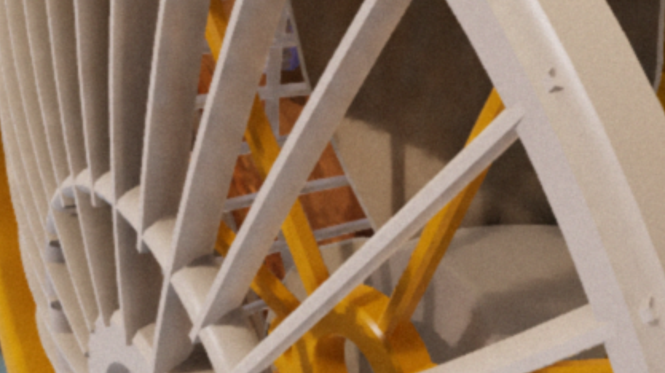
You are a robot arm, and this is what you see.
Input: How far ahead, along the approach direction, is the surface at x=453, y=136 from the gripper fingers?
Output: 10.9 centimeters
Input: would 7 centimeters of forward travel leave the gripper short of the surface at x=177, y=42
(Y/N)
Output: N
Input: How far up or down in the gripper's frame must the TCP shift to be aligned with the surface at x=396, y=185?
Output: down by 4.1 centimeters
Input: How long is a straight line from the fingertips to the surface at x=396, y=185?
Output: 11.8 centimeters
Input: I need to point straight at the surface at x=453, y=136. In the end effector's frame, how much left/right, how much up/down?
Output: right by 1.0 centimeters, down by 3.2 centimeters
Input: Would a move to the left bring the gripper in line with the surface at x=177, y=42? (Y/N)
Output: Y
